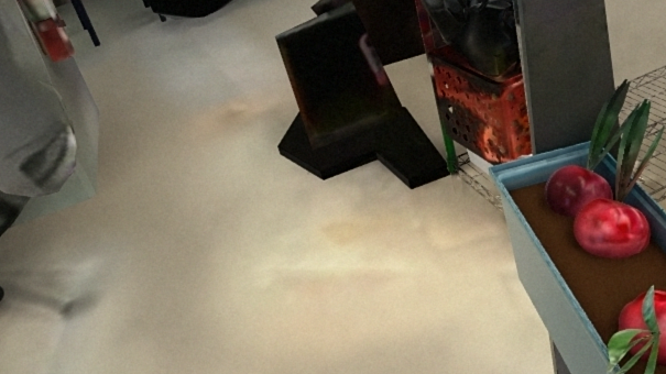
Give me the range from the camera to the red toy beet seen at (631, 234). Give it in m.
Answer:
0.48 metres
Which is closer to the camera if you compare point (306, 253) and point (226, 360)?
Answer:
point (226, 360)
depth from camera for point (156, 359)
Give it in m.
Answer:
1.61 metres
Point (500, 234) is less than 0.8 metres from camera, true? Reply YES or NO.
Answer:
NO
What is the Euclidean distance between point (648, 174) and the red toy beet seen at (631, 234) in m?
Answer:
1.36 metres
